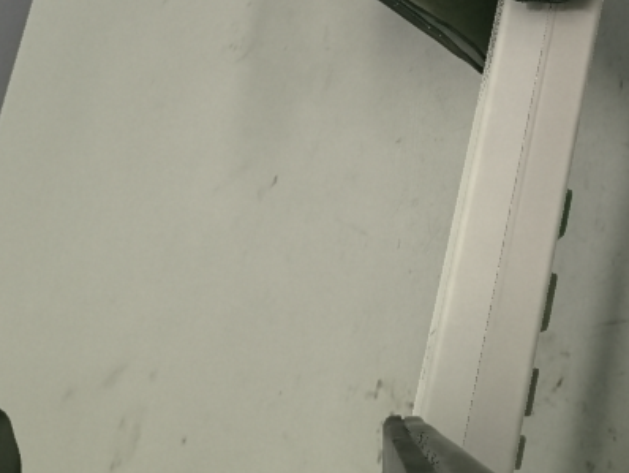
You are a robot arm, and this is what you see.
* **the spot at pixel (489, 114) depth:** 19.0 centimetres
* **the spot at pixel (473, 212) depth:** 18.7 centimetres
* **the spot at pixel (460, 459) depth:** 9.7 centimetres
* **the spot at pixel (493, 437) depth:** 17.9 centimetres
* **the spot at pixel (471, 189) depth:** 18.8 centimetres
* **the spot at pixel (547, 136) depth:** 18.8 centimetres
